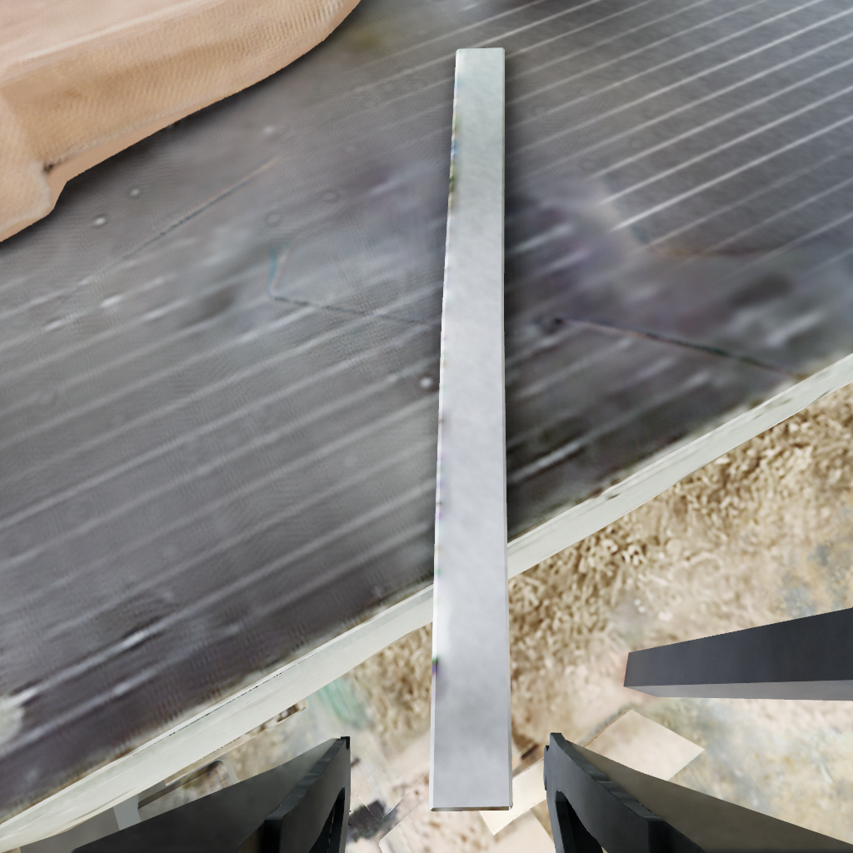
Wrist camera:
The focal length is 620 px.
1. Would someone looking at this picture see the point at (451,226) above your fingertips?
yes
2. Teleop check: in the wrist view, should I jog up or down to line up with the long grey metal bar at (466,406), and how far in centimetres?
8.2 centimeters up
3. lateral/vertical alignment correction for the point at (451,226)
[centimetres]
0.4 centimeters right, then 14.4 centimeters up
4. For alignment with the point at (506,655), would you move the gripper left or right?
right
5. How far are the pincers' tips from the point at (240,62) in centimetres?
25.9 centimeters
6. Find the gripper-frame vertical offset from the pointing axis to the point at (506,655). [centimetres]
1.8 centimeters up
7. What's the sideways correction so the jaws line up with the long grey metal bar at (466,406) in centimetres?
0.7 centimeters right
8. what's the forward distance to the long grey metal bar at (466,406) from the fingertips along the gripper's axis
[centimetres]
5.0 centimeters
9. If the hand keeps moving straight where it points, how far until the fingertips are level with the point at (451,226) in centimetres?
8.5 centimeters
